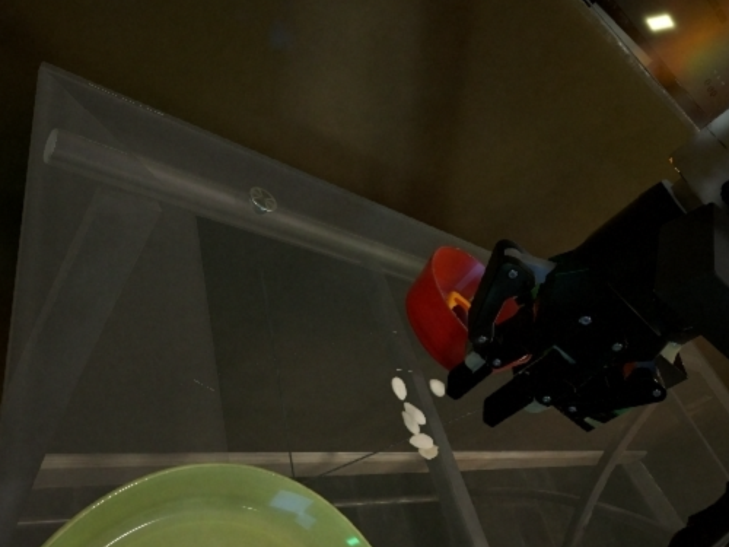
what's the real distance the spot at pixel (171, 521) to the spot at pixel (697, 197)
About 10.8 inches.
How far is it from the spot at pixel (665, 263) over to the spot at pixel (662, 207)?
About 3.0 inches.
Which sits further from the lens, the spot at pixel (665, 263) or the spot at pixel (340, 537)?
The spot at pixel (340, 537).
